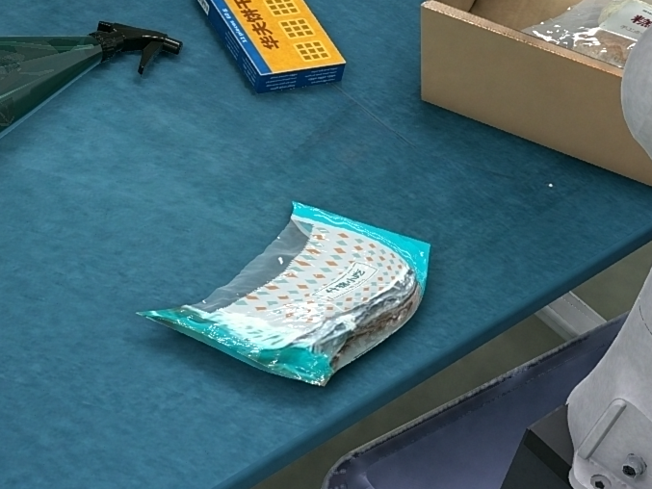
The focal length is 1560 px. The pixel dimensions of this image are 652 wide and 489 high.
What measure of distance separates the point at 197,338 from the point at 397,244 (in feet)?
0.674

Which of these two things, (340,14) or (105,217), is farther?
(340,14)

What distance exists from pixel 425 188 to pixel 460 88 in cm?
12.7

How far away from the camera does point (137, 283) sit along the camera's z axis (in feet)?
4.254

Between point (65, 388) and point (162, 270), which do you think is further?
point (162, 270)

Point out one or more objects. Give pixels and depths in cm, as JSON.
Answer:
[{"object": "yellow snack box", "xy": [277, 57], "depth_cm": 151.5}, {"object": "green spray bottle", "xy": [34, 67], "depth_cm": 136.8}]

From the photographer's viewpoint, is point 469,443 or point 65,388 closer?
point 65,388

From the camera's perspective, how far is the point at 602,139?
150.5 centimetres

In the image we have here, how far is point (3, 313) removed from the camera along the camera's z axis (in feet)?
4.085

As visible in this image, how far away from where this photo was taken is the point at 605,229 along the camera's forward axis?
1.462 meters

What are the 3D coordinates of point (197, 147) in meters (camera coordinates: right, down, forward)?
(-0.118, -0.089, 1.434)

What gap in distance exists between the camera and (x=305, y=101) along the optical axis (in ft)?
4.966

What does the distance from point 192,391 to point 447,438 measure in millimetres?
551

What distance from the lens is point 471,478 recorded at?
167.7cm

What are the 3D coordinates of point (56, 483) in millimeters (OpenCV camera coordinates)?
(-196, 174, 1137)

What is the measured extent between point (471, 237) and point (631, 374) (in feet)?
0.926

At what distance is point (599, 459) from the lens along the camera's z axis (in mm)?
1217

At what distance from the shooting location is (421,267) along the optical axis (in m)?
1.342
